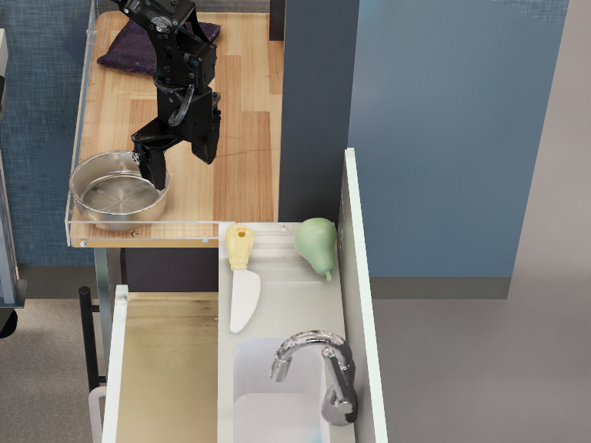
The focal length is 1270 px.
Can you see whether the green toy pear seen at <312, 231> or point <444, 421> is farther from the camera? Return JSON. -> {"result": "point <444, 421>"}
Can you see whether point <241, 225> or point <131, 78> is farther from the camera? Return JSON. -> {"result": "point <131, 78>"}
Can you see whether point <254, 112> or the yellow handled knife seen at <239, 238> is farther from the camera? Return JSON. -> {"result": "point <254, 112>"}
Can you see whether point <298, 34> or point <100, 204> is farther from the camera? Return JSON. -> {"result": "point <100, 204>"}
If I'm looking through this camera, how far away is point <470, 406> (metres)? Return JSON. -> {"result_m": 1.74}
Distance from the green toy pear seen at <312, 231> to point <444, 421> (metres)? Return JSON. -> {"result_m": 0.66}
